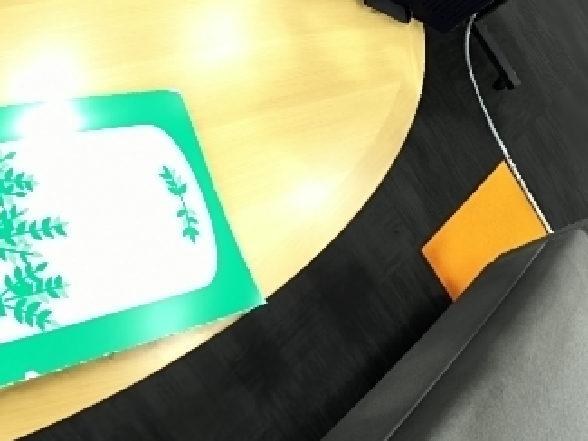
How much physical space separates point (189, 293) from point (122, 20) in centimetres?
24.6

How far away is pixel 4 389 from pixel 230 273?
18.1 cm

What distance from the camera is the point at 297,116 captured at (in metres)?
0.57

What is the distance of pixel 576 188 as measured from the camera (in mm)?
2170

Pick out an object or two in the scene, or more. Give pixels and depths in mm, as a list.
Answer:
- green book (15, 203): 370 mm

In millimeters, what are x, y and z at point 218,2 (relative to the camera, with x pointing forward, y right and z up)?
(567, -71, 212)

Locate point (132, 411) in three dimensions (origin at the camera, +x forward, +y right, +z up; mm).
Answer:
(913, -254, -300)

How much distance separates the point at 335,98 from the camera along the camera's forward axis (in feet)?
2.00

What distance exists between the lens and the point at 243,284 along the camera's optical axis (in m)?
0.44

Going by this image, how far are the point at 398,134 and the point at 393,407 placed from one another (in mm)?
427

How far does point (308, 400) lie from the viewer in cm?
111.7

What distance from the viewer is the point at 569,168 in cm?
219.2

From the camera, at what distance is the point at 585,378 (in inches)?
36.88

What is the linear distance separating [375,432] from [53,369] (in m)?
0.57

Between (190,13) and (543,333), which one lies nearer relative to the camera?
(190,13)

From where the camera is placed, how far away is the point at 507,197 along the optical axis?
1812 mm
